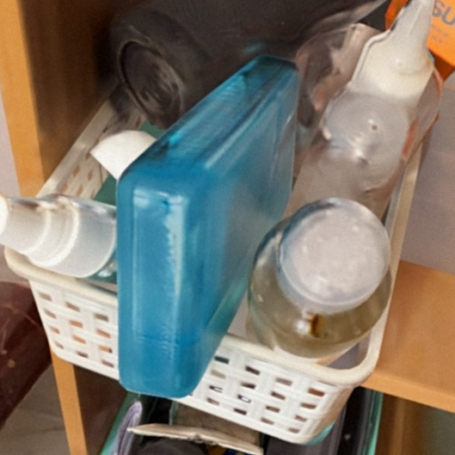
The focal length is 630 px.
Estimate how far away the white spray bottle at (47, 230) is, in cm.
19.9
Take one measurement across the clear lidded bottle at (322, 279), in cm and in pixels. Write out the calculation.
Real size ~ 4.0 cm
Endpoints: (250, 268), (391, 291)
Size in pixels = sqrt((391 - 250)**2 + (291 - 268)**2) = 143 px
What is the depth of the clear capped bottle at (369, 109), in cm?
21.2
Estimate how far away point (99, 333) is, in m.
0.24
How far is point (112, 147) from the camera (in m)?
0.25
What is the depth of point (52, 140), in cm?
25.0
